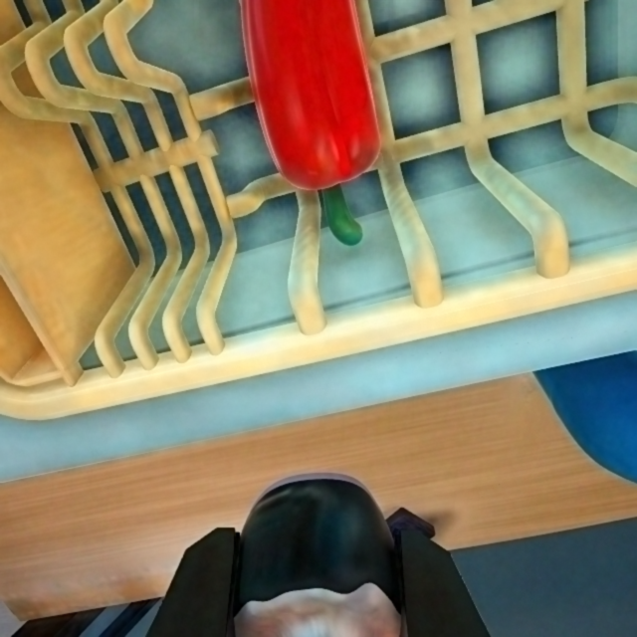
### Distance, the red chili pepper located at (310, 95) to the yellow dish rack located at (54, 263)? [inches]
2.7 inches

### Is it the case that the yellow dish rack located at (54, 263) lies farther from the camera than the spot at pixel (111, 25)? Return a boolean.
True

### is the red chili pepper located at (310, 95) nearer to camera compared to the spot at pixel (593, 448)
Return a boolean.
True

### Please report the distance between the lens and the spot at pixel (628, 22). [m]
It's about 0.128 metres away.

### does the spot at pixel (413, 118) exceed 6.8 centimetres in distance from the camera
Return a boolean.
True

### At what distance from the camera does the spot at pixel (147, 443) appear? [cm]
The spot at pixel (147, 443) sits about 13.3 centimetres away.

